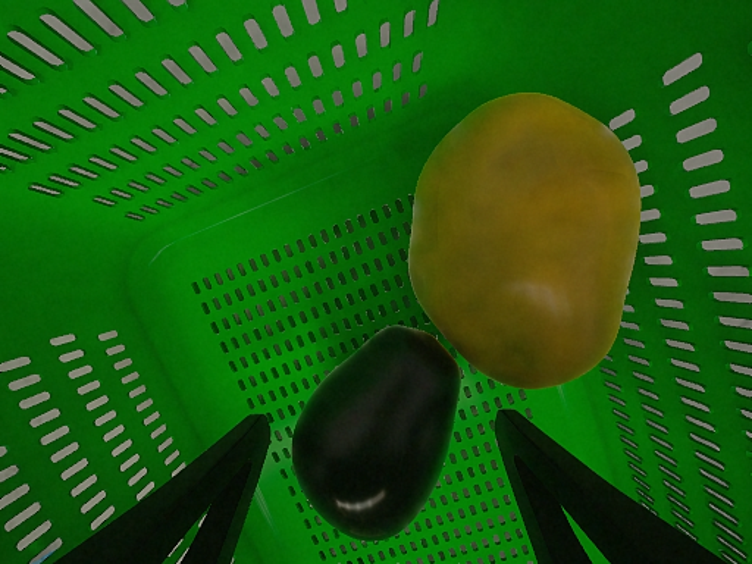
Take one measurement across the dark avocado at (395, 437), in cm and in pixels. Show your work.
Physical span ≈ 5.2 cm
Edges: (311, 396), (444, 462)
Span in the image = √((444 - 311)² + (462 - 396)²) = 148 px
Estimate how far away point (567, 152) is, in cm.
4.9
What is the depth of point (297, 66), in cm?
6.3
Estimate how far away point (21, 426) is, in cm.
7.5
